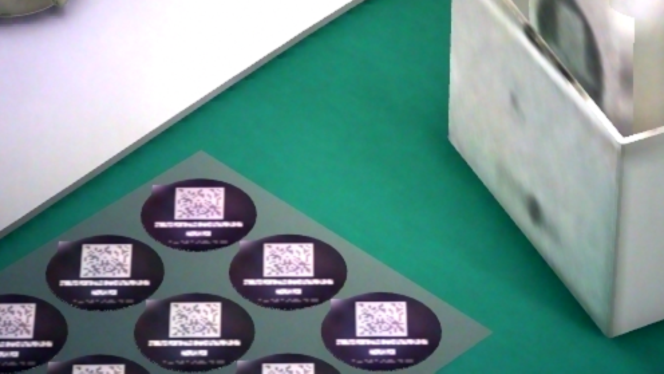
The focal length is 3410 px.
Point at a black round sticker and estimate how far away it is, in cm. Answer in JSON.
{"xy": [186, 205], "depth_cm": 104.5}
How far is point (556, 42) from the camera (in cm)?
99.2
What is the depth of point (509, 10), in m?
1.006
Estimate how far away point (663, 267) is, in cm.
99.7
